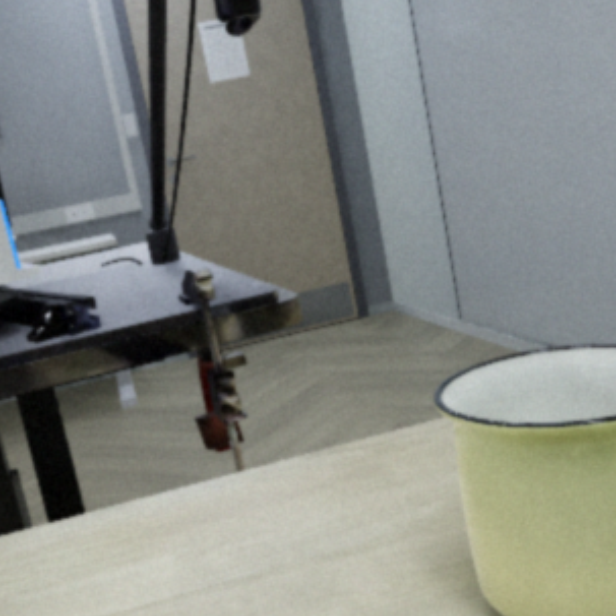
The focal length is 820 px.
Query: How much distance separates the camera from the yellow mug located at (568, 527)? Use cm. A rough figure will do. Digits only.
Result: 28
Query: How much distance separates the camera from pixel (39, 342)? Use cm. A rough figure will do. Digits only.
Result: 73
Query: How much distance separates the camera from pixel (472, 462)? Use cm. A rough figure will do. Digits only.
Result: 31
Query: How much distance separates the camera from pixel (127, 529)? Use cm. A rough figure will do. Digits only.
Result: 47
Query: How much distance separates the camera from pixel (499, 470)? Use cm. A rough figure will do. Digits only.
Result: 29
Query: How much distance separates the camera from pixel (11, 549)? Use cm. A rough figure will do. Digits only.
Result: 47
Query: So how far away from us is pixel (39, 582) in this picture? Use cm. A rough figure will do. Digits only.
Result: 42
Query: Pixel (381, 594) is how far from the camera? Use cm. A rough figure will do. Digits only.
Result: 35
